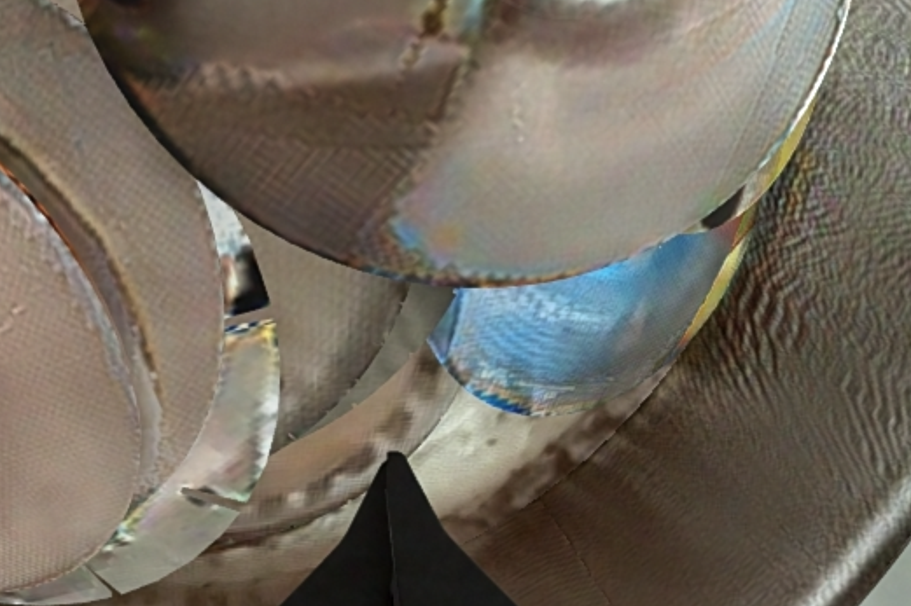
| the spot at pixel (848, 196) position wrt fingertips (inches; count right and up and forward as positive) | +4, +2, +1 |
| closer object to fingertips the spot at pixel (632, 374) vs the spot at pixel (806, 269) | spot at pixel (632, 374) |
